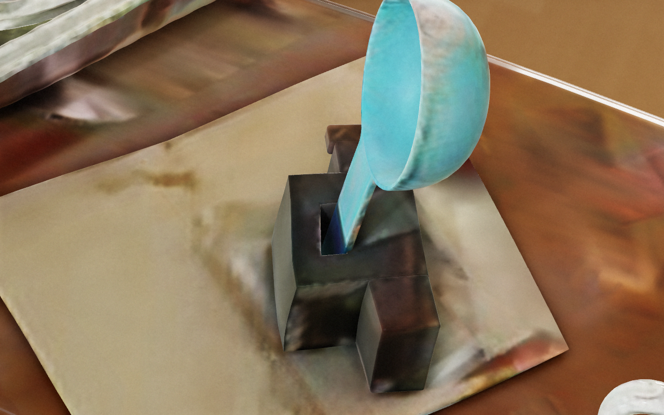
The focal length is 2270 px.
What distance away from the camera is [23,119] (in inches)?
37.42

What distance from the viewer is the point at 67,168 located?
3.068ft

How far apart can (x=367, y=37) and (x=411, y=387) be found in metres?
0.20

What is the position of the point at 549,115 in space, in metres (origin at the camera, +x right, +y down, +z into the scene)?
(0.094, -0.040, 0.982)

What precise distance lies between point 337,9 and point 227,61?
61 millimetres

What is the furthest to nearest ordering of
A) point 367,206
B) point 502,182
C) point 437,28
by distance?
point 502,182
point 367,206
point 437,28

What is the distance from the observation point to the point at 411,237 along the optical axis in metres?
0.87

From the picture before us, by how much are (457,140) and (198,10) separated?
247 millimetres

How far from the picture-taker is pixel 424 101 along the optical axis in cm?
77.5

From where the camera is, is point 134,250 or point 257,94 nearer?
point 134,250

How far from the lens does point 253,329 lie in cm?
88.3

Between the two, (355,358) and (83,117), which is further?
(83,117)

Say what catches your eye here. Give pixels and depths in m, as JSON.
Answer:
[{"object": "blue scoop", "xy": [418, 76], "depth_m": 0.843}]

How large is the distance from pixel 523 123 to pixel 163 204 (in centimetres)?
16.6

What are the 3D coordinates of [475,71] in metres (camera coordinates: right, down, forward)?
(0.050, -0.047, 0.785)

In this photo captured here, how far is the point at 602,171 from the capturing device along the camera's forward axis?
96.4 cm

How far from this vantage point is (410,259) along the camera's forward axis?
0.86m

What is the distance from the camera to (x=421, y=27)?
78.0 centimetres
